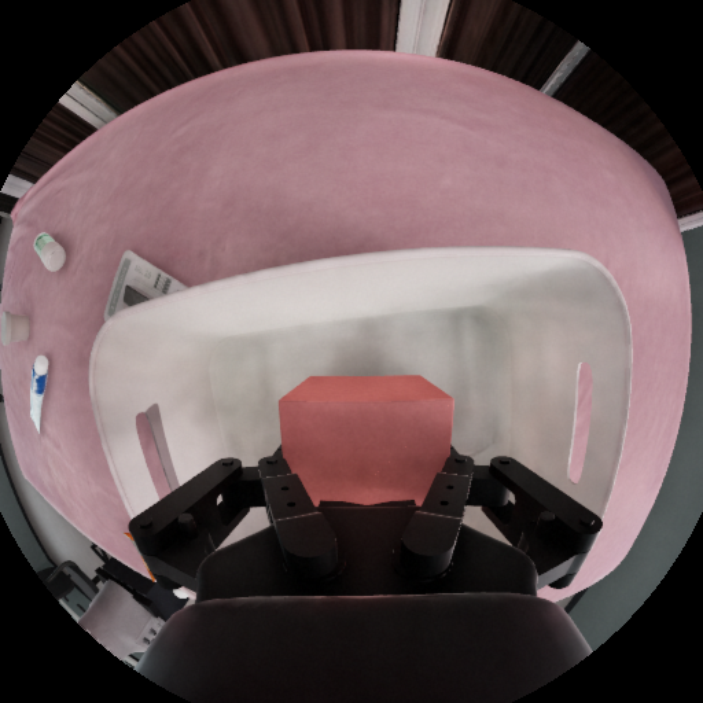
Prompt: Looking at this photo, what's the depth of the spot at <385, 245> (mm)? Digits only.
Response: 179

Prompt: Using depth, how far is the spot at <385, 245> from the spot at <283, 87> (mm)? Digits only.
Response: 219

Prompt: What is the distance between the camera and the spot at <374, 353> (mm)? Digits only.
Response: 182

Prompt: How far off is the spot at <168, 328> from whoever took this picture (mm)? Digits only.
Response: 114

